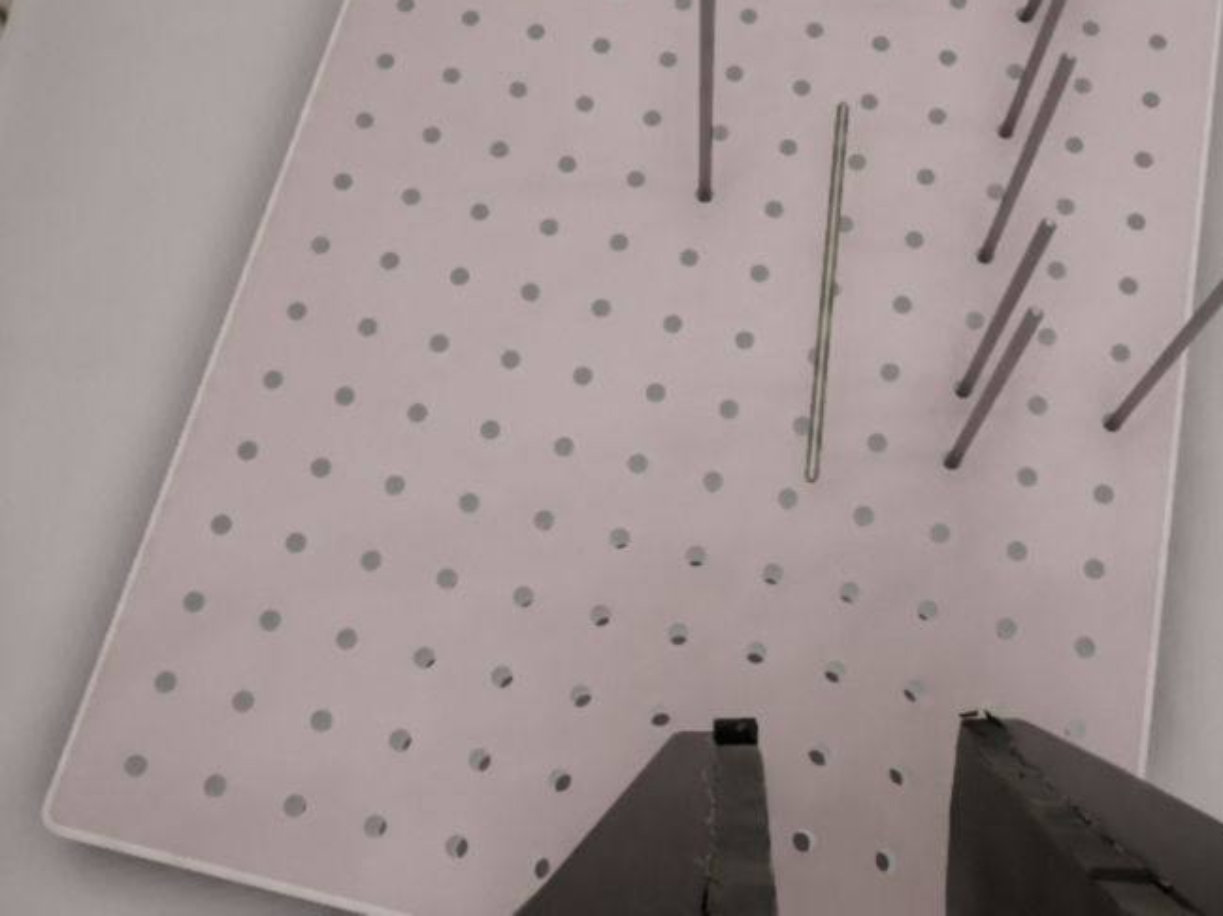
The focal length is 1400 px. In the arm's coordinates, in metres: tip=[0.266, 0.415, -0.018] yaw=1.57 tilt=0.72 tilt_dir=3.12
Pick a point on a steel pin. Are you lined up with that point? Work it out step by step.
Steel pin: pixel (822, 349)
Where the gripper would land if lowered vertically: (781, 858)
Offset right in the image: about 0.006 m
Offset up in the image: about 0.062 m
Image right, in the arm's axes = (cos(yaw), sin(yaw)) = (cos(1.57), sin(1.57)) = (0.001, 1.000)
Image up, in the arm's axes = (-sin(yaw), cos(yaw)) = (-1.000, 0.001)
Move = offset right * image right + offset up * image up = 0.006 * (0.001, 1.000) + 0.062 * (-1.000, 0.001) = (-0.062, 0.006) m
Target = tip + move = (0.266, 0.415) + (-0.062, 0.006) = (0.204, 0.421) m
Distance to move = sqrt((-0.062)^2 + 0.006^2) = 0.062 m
Lined up (within 0.02 m)? 0.062 >= 0.02, so no
